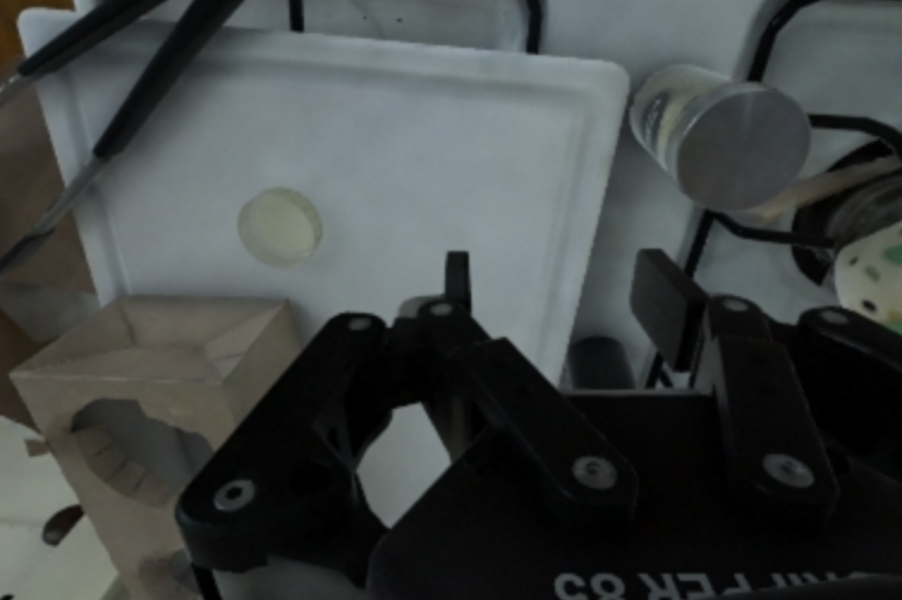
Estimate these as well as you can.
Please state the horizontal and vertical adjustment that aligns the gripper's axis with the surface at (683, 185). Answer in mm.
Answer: You'd move 54 millimeters right and 20 millimeters up.
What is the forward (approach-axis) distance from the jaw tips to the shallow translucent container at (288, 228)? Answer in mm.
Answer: It's 107 millimeters.
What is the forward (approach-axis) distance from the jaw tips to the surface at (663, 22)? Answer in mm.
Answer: It's 123 millimeters.
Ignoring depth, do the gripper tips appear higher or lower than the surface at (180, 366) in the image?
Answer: The gripper tips are higher in the image.
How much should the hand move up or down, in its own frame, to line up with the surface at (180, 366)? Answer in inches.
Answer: Move 2.9 inches down.
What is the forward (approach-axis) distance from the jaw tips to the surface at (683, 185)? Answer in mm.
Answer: It's 34 millimeters.
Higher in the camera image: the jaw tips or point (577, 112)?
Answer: In the camera image, point (577, 112) appears higher than the jaw tips.
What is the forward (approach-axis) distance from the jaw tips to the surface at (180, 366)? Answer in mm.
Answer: It's 52 millimeters.
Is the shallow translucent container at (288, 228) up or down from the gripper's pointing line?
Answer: You'd move down.
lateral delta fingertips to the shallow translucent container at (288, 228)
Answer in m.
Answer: Approximately 0.119 meters left.
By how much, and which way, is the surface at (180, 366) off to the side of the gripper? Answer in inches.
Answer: My estimate is 6.4 inches left.
